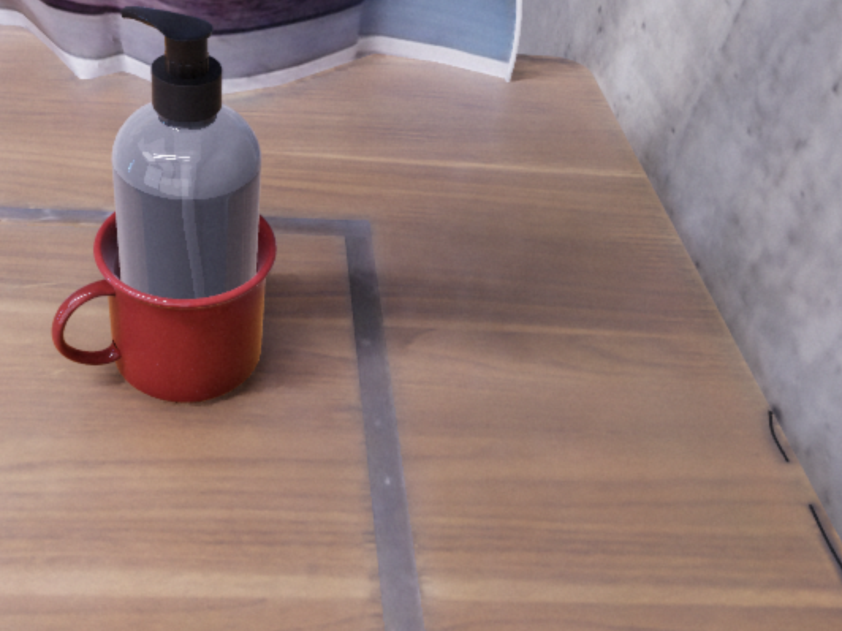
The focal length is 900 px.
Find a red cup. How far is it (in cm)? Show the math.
Position in the image: (220, 342)
Endpoints: (82, 287), (262, 316)
Apparent span = √((262 − 82)² + (316 − 287)²) = 182 px
Actual span ≈ 9.2 cm
Distance = focal length × actual span / apparent span = 900 × 9.2 / 182 = 45.5 cm
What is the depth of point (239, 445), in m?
0.464
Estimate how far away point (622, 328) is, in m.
0.556
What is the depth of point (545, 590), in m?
0.418
